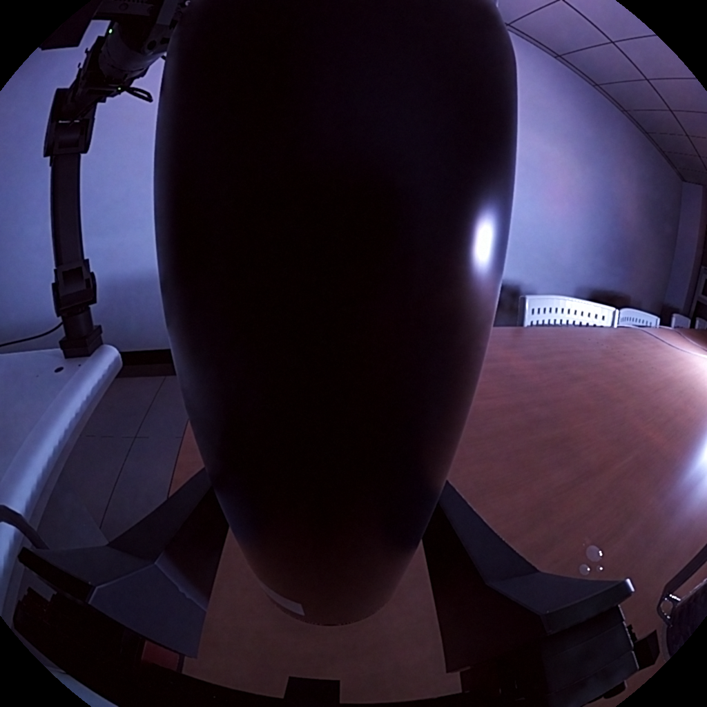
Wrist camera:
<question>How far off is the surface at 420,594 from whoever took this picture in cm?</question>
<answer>Approximately 14.6 cm</answer>
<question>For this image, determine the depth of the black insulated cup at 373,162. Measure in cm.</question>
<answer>Approximately 2.4 cm</answer>
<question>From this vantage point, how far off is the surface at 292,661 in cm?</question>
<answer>Approximately 10.2 cm</answer>
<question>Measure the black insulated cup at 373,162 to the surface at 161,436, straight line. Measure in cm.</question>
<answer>Approximately 155.6 cm</answer>
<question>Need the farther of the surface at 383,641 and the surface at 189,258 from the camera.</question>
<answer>The surface at 383,641</answer>
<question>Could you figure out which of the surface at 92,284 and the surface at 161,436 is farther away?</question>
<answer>The surface at 161,436</answer>
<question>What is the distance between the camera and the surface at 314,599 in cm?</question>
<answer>Approximately 6.7 cm</answer>
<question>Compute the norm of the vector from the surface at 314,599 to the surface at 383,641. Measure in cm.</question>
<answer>Approximately 10.9 cm</answer>
